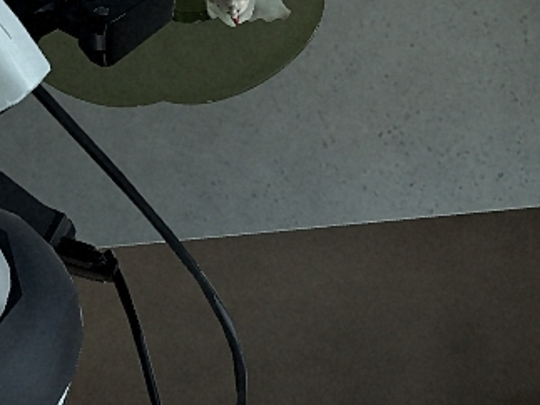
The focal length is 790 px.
Assess if the point at (x=19, y=384) is at a larger distance from the camera than the point at (x=328, y=263). Answer yes or no.
Answer: No
Assess if the point at (x=410, y=144) is at a larger distance from the camera than the point at (x=194, y=369). Answer yes or no.
Answer: No
Assess if the point at (x=366, y=131) is at a larger distance from the camera than the point at (x=256, y=283). Answer yes or no.
Answer: No
Find the depth of the point at (x=443, y=278). Answer in inches. Leave out the unit.
Answer: 34.4
What's the distance between the point at (x=19, y=384) and the point at (x=328, y=263) (inches)? Leave out the unit.
Answer: 26.7
